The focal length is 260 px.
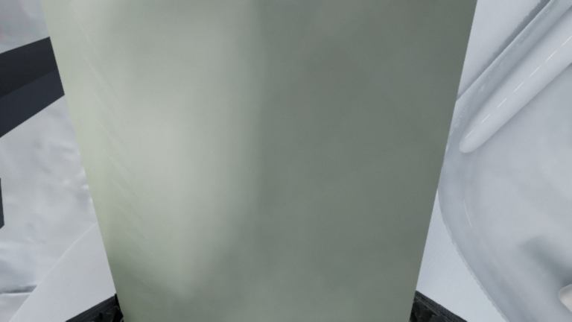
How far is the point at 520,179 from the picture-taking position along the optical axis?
7.15 inches

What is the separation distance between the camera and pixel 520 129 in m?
0.187

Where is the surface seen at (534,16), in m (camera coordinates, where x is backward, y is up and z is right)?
(-0.189, 0.104, 0.178)

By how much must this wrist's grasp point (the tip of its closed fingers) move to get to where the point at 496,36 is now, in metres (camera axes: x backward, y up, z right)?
(-0.104, 0.139, 0.161)

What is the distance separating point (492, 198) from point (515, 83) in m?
0.083

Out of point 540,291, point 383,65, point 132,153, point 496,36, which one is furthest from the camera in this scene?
point 496,36

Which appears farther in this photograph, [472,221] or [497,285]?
[472,221]

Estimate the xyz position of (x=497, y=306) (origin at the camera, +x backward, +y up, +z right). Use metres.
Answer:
(-0.159, -0.088, 0.128)

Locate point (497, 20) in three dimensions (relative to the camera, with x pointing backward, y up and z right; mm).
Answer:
(-189, 101, 152)

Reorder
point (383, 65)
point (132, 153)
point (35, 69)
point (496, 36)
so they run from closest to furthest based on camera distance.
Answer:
point (383, 65) → point (132, 153) → point (496, 36) → point (35, 69)

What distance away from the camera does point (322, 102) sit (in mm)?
25

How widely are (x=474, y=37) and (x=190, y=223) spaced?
0.240 meters

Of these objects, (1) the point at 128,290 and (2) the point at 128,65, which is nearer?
(2) the point at 128,65

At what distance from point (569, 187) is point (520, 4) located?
0.419 ft

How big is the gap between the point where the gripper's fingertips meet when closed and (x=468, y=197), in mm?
188

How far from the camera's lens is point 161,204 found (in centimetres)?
4.5

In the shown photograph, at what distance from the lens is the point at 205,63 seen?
0.103 ft

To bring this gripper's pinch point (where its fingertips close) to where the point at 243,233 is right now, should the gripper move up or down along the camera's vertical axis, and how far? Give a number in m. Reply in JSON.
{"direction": "up", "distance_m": 0.037}

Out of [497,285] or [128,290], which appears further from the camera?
[497,285]

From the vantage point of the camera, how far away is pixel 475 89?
0.207 m

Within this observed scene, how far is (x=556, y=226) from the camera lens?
161 mm

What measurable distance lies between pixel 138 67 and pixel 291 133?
0.026m

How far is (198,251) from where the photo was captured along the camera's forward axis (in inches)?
1.70

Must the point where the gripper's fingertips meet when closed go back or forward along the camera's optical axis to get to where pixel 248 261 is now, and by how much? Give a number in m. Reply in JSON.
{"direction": "back", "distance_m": 0.054}

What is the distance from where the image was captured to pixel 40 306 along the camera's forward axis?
455 millimetres

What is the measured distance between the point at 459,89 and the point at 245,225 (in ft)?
0.811
